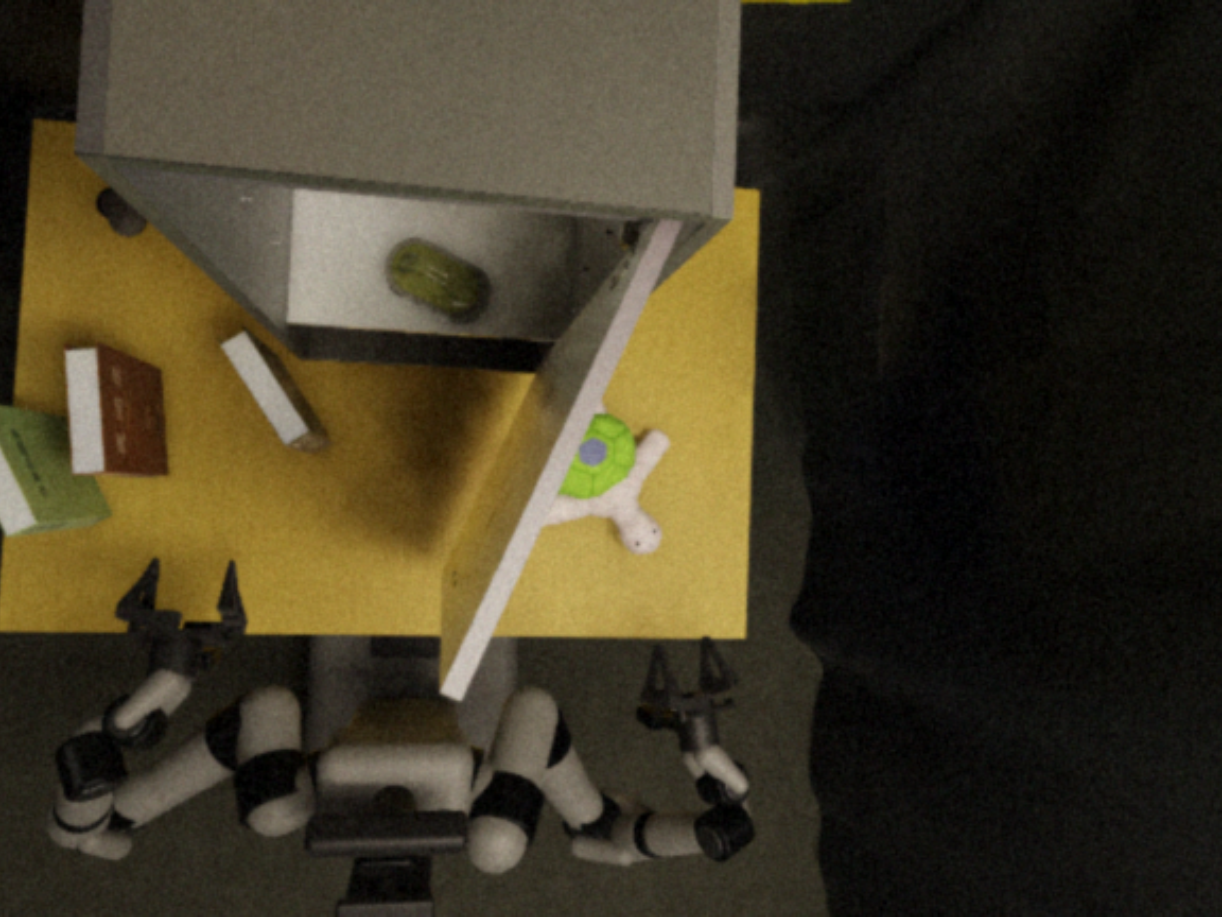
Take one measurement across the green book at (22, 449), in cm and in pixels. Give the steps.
Real size ≈ 19.3 cm
Edge pixels: (0, 405), (62, 530)
Size in the image = √((62 − 0)² + (530 − 405)²) = 140 px
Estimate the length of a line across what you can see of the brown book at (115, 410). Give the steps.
Real size ≈ 17.5 cm
Edge pixels: (111, 348), (120, 477)
Size in the image = √((120 − 111)² + (477 − 348)²) = 129 px
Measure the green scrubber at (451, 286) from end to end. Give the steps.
Real size ≈ 14.0 cm
Edge pixels: (388, 255), (487, 305)
Size in the image = √((487 − 388)² + (305 − 255)²) = 111 px
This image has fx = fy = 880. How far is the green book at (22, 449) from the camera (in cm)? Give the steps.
Depth = focal length × real size ÷ size in the image = 880 × 19.3 ÷ 140 = 121.3 cm
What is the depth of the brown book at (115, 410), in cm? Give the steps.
Depth = focal length × real size ÷ size in the image = 880 × 17.5 ÷ 129 = 119.4 cm
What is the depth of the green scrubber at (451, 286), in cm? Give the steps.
Depth = focal length × real size ÷ size in the image = 880 × 14.0 ÷ 111 = 111.0 cm
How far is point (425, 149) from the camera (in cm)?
54.9
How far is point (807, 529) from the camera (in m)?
2.380
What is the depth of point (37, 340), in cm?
138.0
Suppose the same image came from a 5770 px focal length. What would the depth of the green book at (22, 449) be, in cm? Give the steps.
Depth = focal length × real size ÷ size in the image = 5770 × 19.3 ÷ 140 = 795.4 cm
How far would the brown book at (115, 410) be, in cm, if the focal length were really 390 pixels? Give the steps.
Depth = focal length × real size ÷ size in the image = 390 × 17.5 ÷ 129 = 52.9 cm
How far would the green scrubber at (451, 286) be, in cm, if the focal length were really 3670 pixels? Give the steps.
Depth = focal length × real size ÷ size in the image = 3670 × 14.0 ÷ 111 = 462.9 cm
